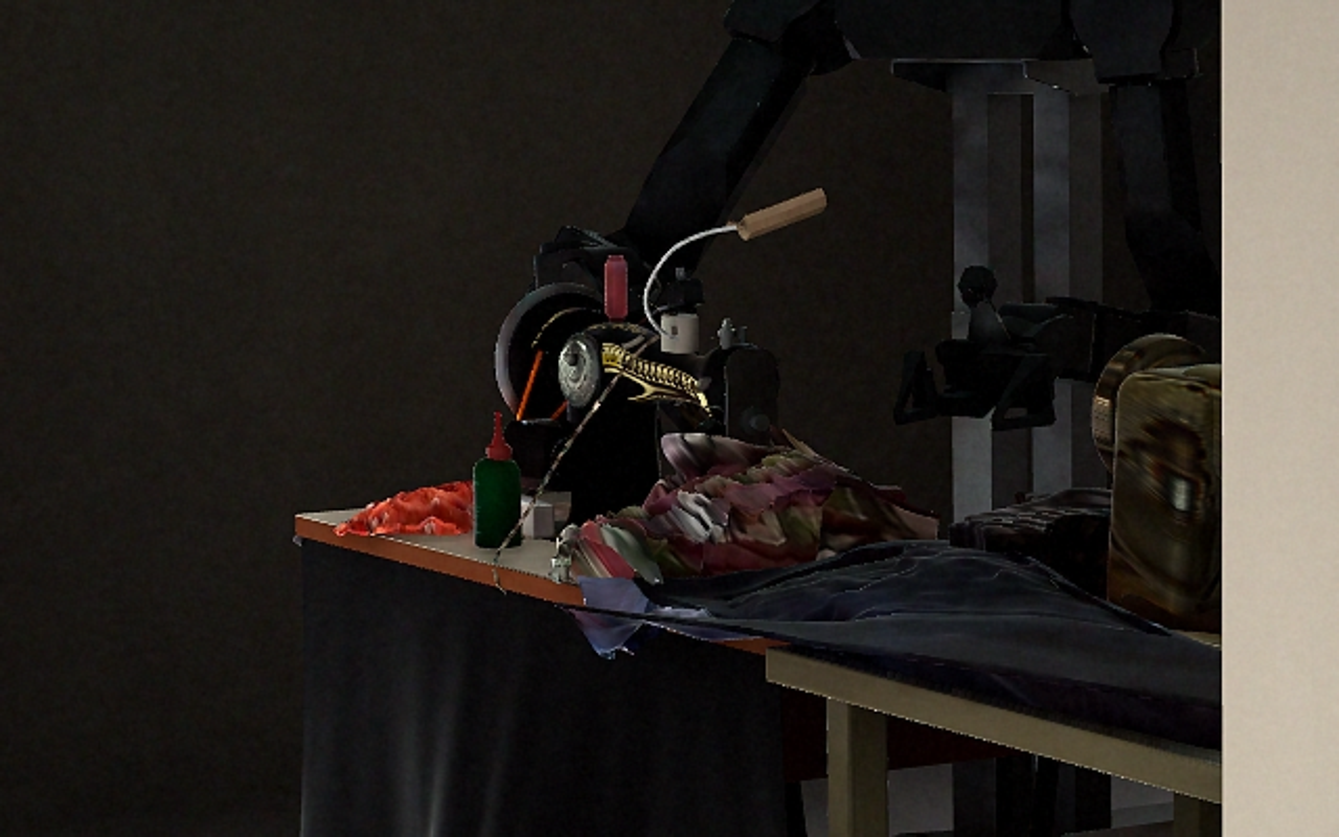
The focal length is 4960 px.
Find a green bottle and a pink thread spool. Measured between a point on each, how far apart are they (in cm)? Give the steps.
Green bottle: pixel (490, 517), depth ≈ 430.2 cm
Pink thread spool: pixel (618, 308), depth ≈ 440.0 cm
Gap in the image plane ≈ 21.4 cm
Depth gap = 440.0 − 430.2 = 9.8 cm
Total distance = √(gap in the image plane² + depth gap²) = √(21.4² + 9.8²) = 23.5 cm
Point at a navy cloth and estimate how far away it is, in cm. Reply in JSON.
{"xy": [881, 589], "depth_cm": 378.1}
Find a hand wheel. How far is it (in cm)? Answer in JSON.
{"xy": [517, 329], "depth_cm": 446.2}
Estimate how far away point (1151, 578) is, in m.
3.660
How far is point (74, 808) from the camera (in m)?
6.204
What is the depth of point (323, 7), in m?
6.272
